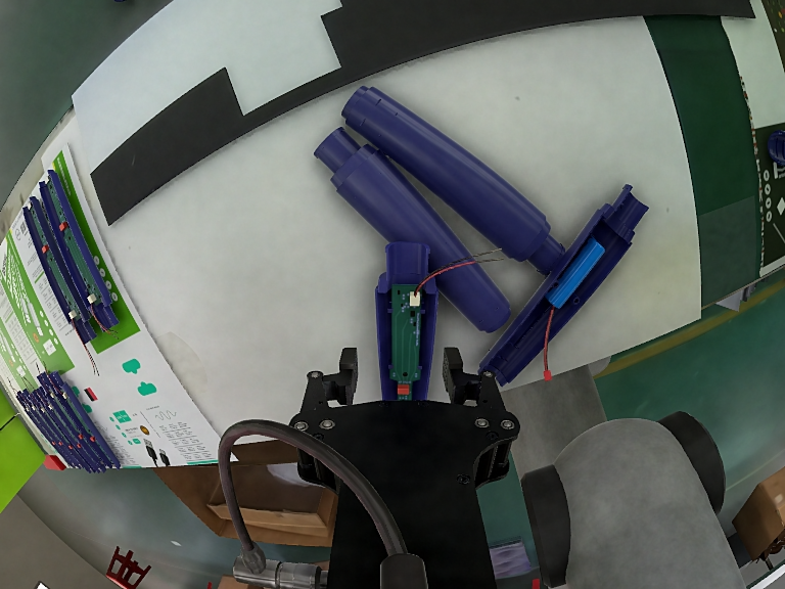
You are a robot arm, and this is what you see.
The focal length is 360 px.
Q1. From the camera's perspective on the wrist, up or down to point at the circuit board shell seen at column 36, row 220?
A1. Move the hand up.

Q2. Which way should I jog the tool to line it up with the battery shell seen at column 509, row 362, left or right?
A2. My answer: right.

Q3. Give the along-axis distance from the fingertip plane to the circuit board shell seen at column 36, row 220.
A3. Close to 7.6 cm.

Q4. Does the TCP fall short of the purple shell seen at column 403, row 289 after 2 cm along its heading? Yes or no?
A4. yes

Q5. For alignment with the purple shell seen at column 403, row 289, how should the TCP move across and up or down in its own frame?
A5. Jog 0.2 cm to the right and 3.0 cm up.

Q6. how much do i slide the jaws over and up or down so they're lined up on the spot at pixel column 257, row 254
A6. Move the gripper 10.3 cm to the left and 4.7 cm up.

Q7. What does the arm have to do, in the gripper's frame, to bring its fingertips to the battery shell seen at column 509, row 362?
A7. Using the gripper's own axes, the move from the fingertips to the battery shell seen at column 509, row 362 is 8.3 cm to the right, 3.1 cm down and 5.2 cm forward.

